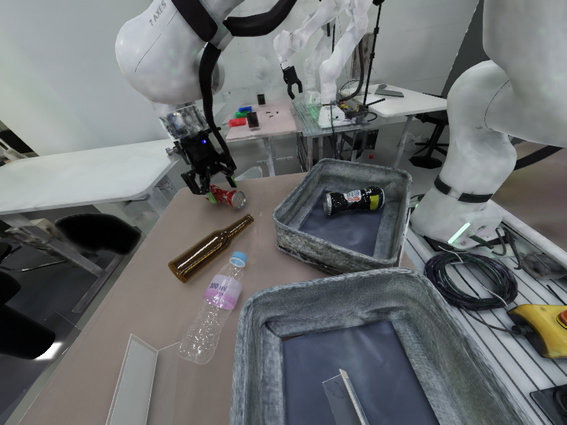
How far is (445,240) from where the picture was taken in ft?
1.577

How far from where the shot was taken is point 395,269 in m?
0.209

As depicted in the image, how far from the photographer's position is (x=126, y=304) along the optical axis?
0.336 m

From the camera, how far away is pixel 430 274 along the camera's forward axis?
16.69 inches

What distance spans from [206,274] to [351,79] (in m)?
2.168

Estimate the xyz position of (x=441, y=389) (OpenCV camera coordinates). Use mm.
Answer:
(180, 202, 202)

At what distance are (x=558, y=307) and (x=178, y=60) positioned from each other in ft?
2.491

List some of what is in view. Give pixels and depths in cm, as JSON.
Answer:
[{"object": "clear plastic bottle", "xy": [195, 349], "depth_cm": 22.8}, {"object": "brown glass bottle", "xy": [190, 269], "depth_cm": 33.2}, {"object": "cable coil", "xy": [502, 282], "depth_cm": 39.1}, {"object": "red crumpled cola can", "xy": [233, 196], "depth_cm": 47.9}]

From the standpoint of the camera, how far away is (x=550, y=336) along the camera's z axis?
30.6 cm

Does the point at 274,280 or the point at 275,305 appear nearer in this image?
the point at 275,305

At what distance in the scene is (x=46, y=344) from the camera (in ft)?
3.504

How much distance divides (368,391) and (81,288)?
6.842 ft

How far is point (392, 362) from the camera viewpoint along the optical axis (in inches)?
9.05

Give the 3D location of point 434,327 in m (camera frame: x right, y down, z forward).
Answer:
(0.174, 0.133, 0.203)

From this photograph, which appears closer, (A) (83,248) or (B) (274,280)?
(B) (274,280)

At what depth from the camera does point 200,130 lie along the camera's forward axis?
40.6cm

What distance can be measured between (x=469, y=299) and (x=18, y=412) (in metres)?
1.983

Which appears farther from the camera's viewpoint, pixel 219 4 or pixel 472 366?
pixel 219 4
